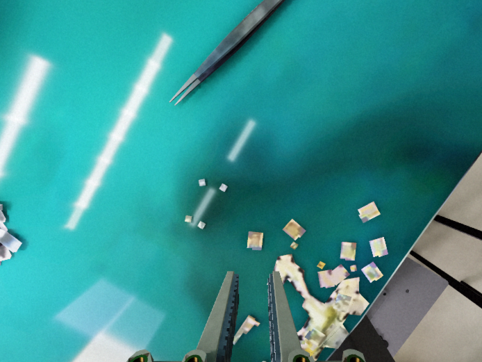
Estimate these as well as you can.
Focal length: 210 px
The alignment correction needed for the dark grey tweezers in the end effector's frame is 1 in to the left and 6 in up.
In the pointing direction, the distance still to close between the jaws and the dark grey tweezers is 1 in.
Pointing the fingers straight at the beige angular scrap at [249, 322] calls for a shift of 0 in to the left and 2 in down.
The TCP reaches pixel [202, 176] after a tool-frame translation of 2 in to the left, 3 in up and 1 in forward.
With respect to the fingers, pixel [80, 240] is located on the left.
